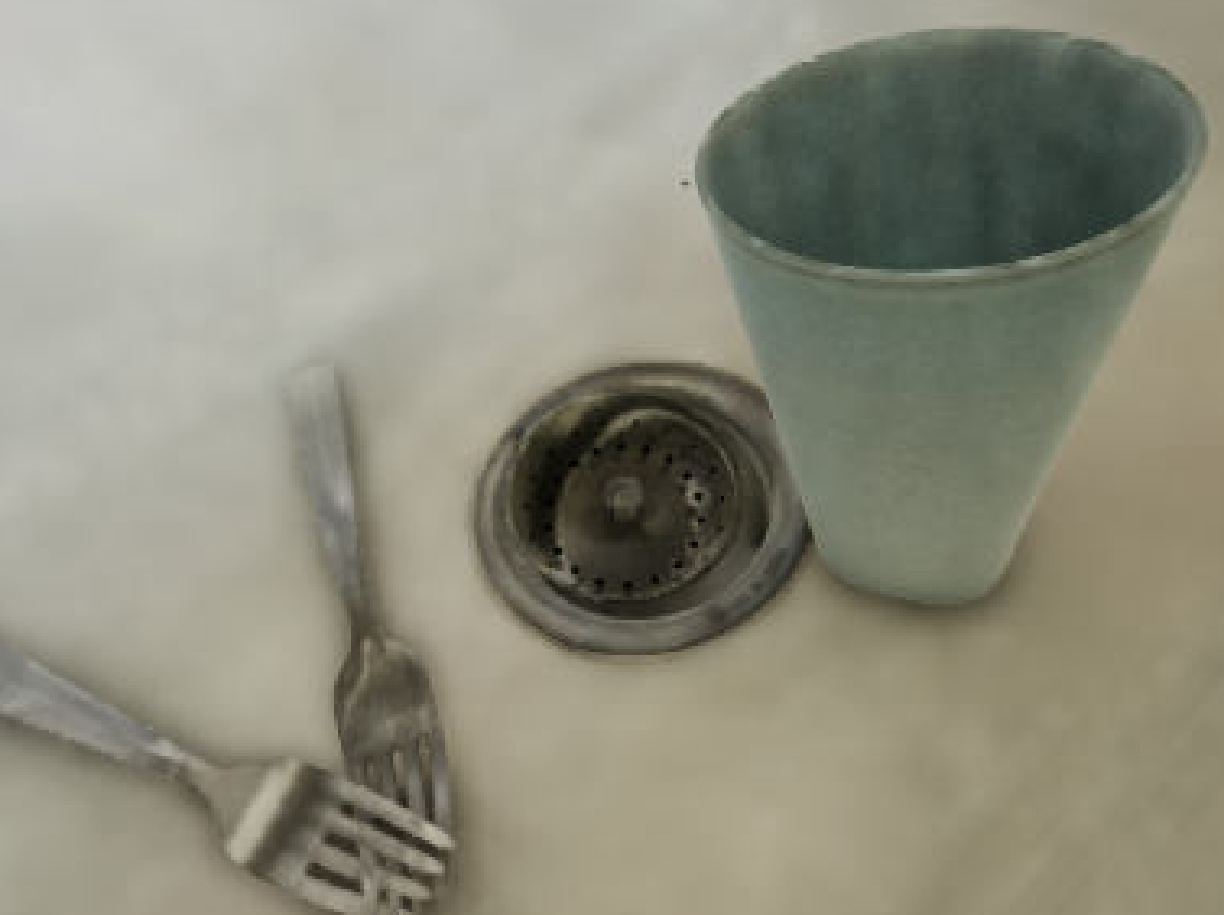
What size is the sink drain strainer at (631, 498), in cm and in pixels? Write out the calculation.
Actual span ≈ 8.0 cm
Edges: (503, 498), (742, 498)
Span in pixels = 742 - 503 = 239 px
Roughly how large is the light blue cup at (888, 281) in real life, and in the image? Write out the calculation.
Actual span ≈ 11.1 cm
Edges: (793, 476), (1013, 29)
Span in pixels = sqrt((1013 - 793)^2 + (476 - 29)^2) = 498 px
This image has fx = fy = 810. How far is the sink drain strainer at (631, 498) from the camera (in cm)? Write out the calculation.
Depth = focal length * actual span / span in pixels = 810 * 8.0 / 239 = 27.1 cm
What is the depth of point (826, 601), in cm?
22.9
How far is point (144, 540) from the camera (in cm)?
27.6
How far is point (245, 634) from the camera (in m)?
0.247
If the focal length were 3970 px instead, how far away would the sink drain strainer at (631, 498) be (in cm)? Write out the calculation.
Depth = focal length * actual span / span in pixels = 3970 * 8.0 / 239 = 132.9 cm
